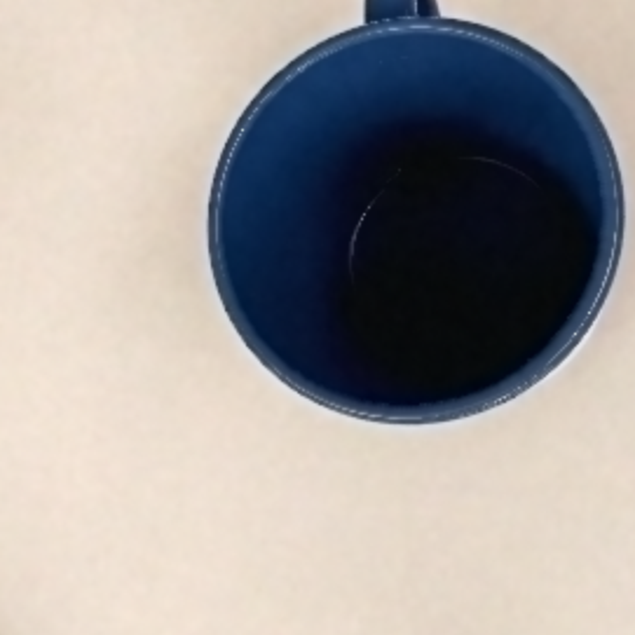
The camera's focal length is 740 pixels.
- What depth would a depth sensor at the camera report for the surface at column 59, row 190? Round it.
- 11 inches
- I want to know how far the blue mug at column 415, row 235 is from the camera. Round it.
- 9 inches
- I'm trying to tell which is farther from the camera, the surface at column 106, row 390 or the surface at column 533, row 160.
- The surface at column 106, row 390
- the depth at the surface at column 90, row 280? Round it.
- 11 inches
- Tell me how far into the scene the surface at column 298, row 338 sits, measured from the camera. Round it.
- 7 inches
- camera to the surface at column 3, row 200 distance pls
Round it.
- 12 inches
- Camera distance of the surface at column 64, row 31? Round it.
- 11 inches
